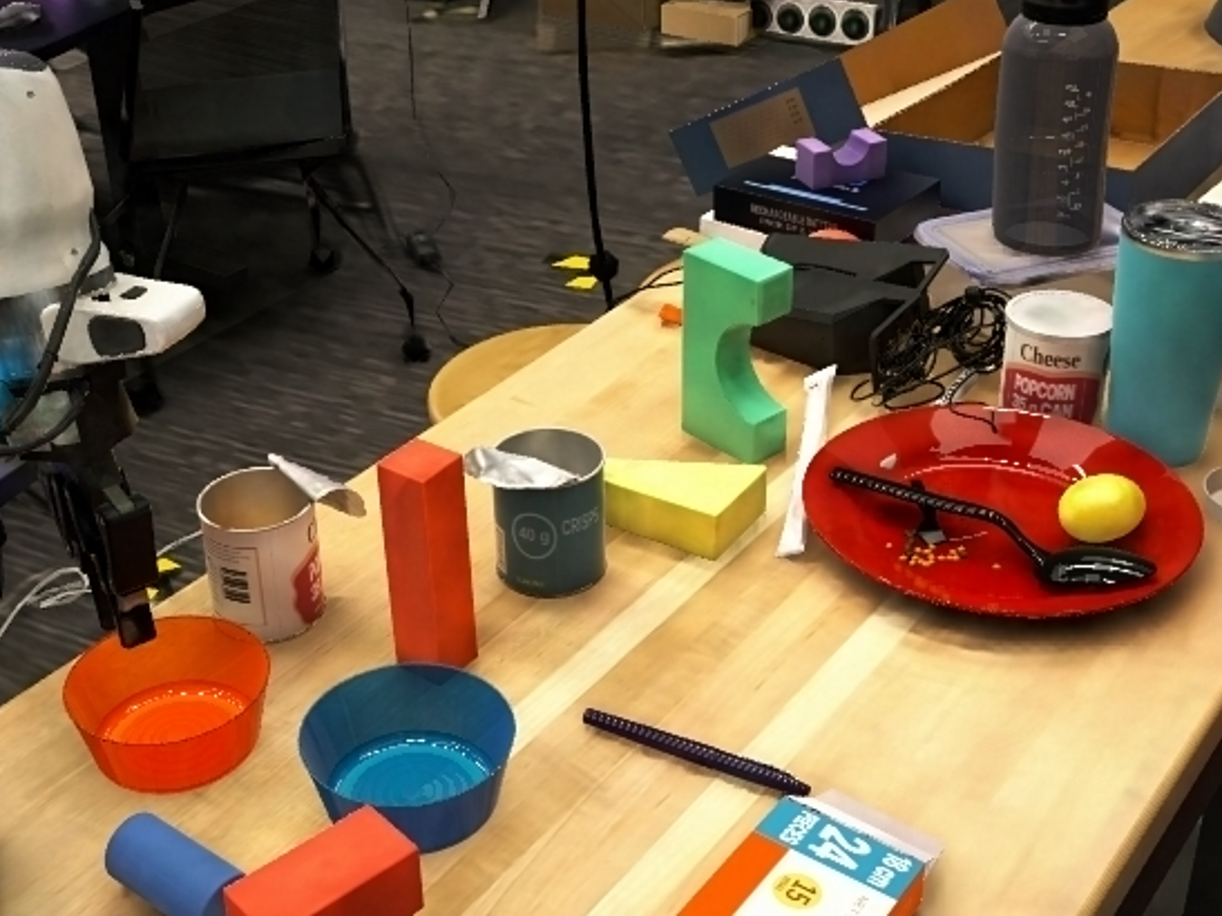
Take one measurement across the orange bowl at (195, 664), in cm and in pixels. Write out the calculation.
Actual span ≈ 11.6 cm
Opposite edges: (80, 736), (269, 673)
Span in pixels = √((269 - 80)² + (736 - 673)²) = 199 px
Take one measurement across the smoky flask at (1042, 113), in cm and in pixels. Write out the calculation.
Actual span ≈ 8.6 cm
Opposite edges: (996, 109), (1110, 119)
Span in pixels = √((1110 - 996)² + (119 - 109)²) = 114 px
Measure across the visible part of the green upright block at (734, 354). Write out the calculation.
Actual span ≈ 15.7 cm
Opposite edges: (730, 455), (739, 245)
Span in pixels = √((739 - 730)² + (455 - 245)²) = 210 px
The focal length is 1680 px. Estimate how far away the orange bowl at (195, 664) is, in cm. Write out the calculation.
Depth = focal length · actual span / span in pixels = 1680 · 11.6 / 199 = 97.9 cm
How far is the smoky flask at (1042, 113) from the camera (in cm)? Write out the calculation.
Depth = focal length · actual span / span in pixels = 1680 · 8.6 / 114 = 126.7 cm
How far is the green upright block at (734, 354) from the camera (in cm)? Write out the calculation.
Depth = focal length · actual span / span in pixels = 1680 · 15.7 / 210 = 125.6 cm
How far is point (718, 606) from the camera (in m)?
1.085
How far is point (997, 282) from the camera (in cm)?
134.0
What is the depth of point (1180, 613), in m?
1.052
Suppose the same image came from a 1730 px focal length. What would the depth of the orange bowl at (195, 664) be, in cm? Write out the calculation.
Depth = focal length · actual span / span in pixels = 1730 · 11.6 / 199 = 100.8 cm
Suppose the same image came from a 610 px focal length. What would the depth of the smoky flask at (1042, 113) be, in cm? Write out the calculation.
Depth = focal length · actual span / span in pixels = 610 · 8.6 / 114 = 46.0 cm
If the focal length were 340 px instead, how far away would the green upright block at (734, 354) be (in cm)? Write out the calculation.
Depth = focal length · actual span / span in pixels = 340 · 15.7 / 210 = 25.4 cm
